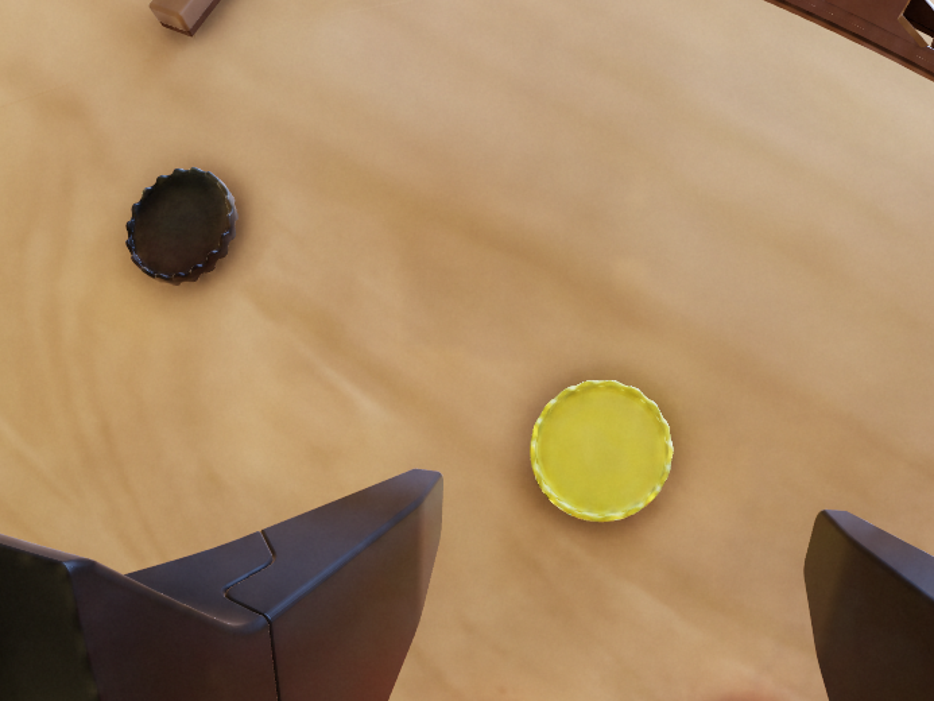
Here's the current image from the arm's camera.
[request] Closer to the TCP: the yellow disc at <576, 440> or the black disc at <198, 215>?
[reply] The nearer one: the yellow disc.
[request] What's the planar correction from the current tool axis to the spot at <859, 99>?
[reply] It needs 69 millimetres right and 65 millimetres up.
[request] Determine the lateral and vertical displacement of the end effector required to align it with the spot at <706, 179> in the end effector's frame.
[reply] Slide 23 millimetres right and 41 millimetres up.
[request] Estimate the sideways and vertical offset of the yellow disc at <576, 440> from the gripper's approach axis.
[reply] The gripper should go 9 millimetres left and 15 millimetres down.
